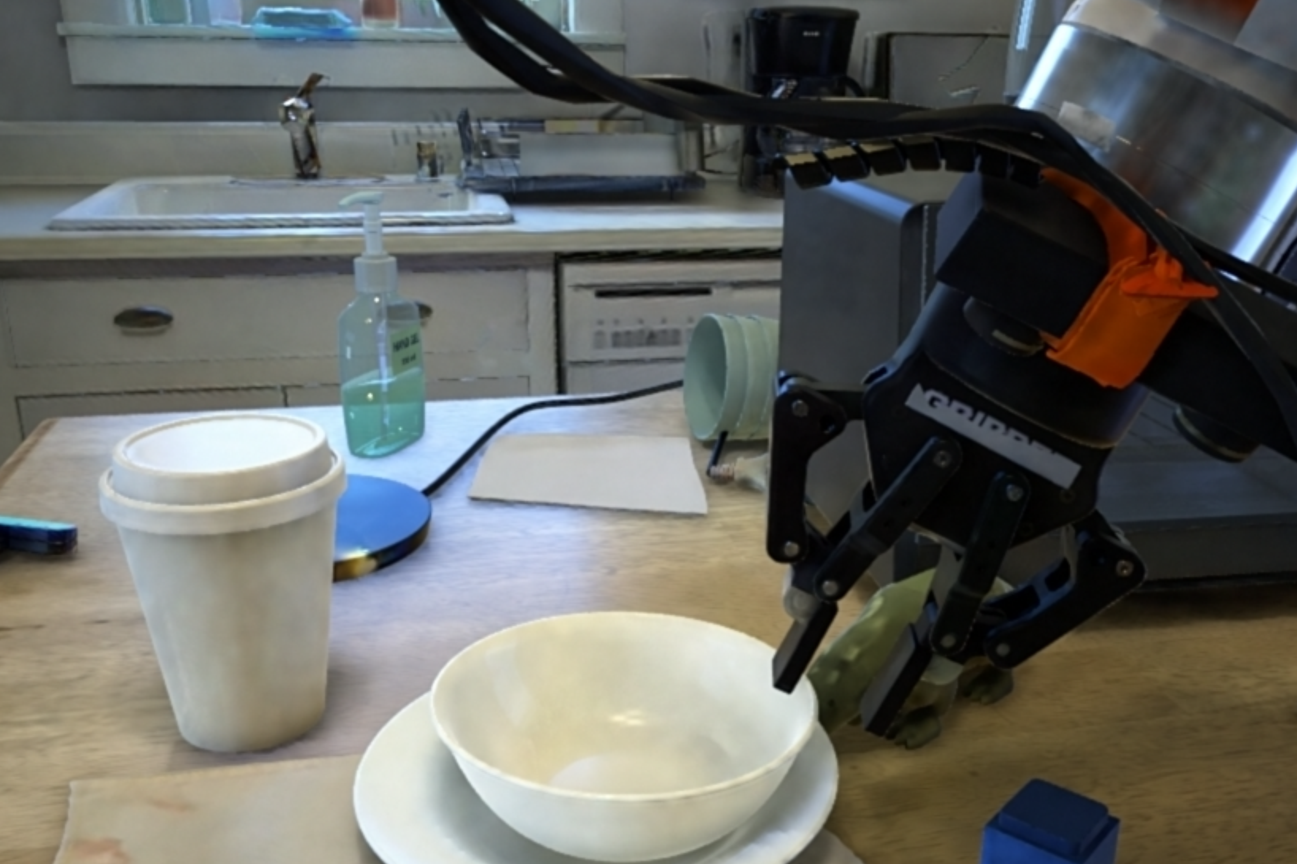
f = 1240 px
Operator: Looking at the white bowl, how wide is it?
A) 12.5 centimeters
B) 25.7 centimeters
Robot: A) 12.5 centimeters
